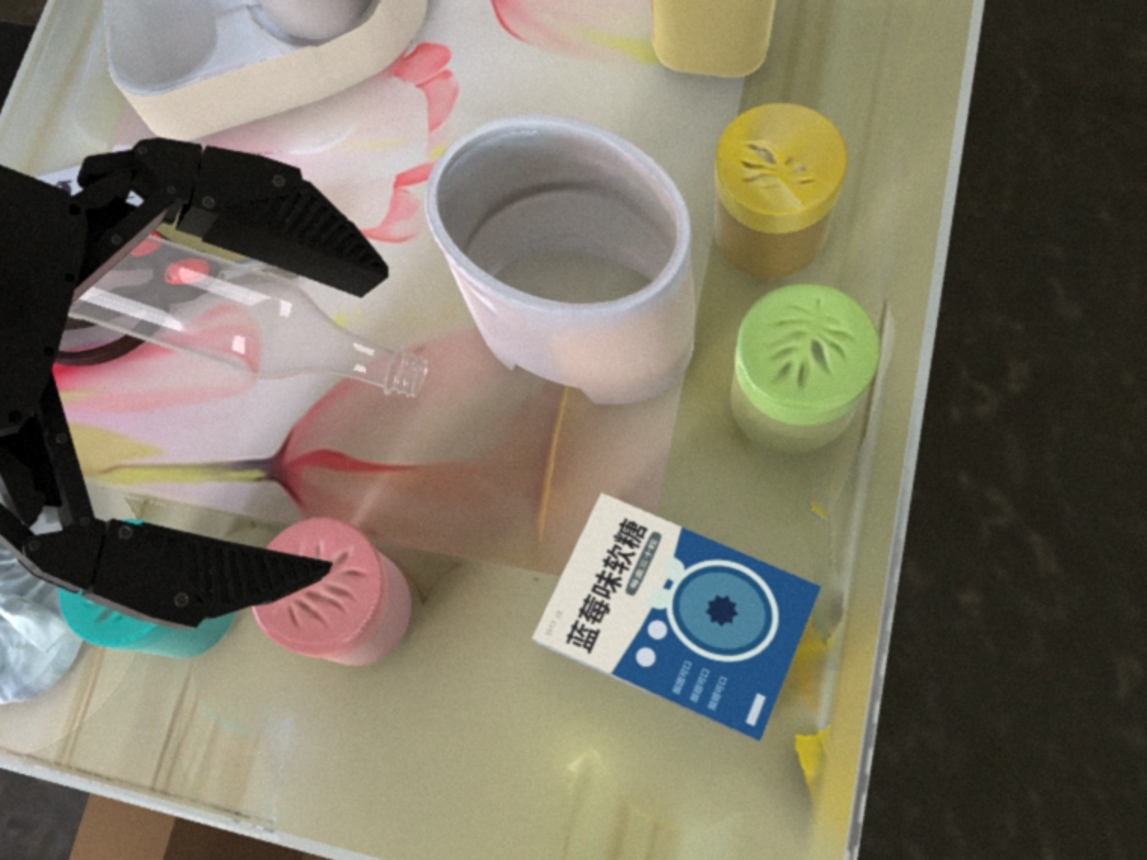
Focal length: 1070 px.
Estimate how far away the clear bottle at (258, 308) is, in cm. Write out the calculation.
Physical size ≈ 5.7 cm
Opposite edges: (237, 372), (271, 273)
Size in the image = √((271 - 237)² + (372 - 273)²) = 105 px
Depth = focal length × physical size / size in the image = 1070 × 5.7 / 105 = 58.1 cm
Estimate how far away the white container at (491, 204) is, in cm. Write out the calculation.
Physical size ≈ 16.3 cm
Opposite edges: (509, 114), (646, 398)
Size in the image = √((646 - 509)² + (398 - 114)²) = 315 px
Depth = focal length × physical size / size in the image = 1070 × 16.3 / 315 = 55.4 cm
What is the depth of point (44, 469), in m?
0.34
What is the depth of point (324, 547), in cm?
50.0
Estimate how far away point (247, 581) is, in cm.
35.3
